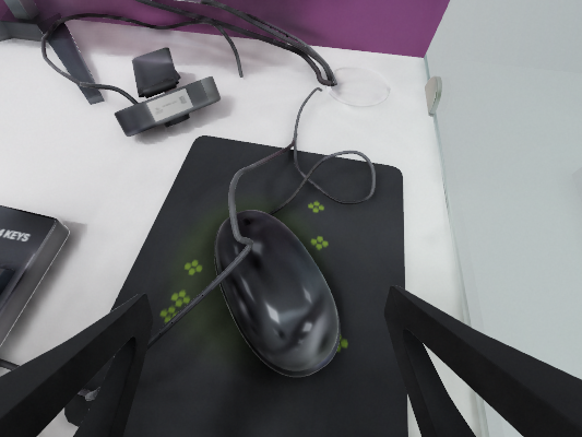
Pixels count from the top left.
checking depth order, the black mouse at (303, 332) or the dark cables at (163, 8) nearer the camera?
The black mouse
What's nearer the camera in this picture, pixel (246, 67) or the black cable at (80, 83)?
The black cable at (80, 83)
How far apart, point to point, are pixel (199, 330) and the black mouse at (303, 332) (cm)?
6.7 cm
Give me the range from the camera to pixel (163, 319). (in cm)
17.8 cm
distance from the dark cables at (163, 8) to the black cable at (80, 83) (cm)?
13.2 cm
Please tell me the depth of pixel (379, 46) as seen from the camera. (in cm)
34.4 cm
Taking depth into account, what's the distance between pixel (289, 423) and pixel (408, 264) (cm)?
12.5 cm
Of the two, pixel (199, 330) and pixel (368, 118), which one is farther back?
Pixel (368, 118)
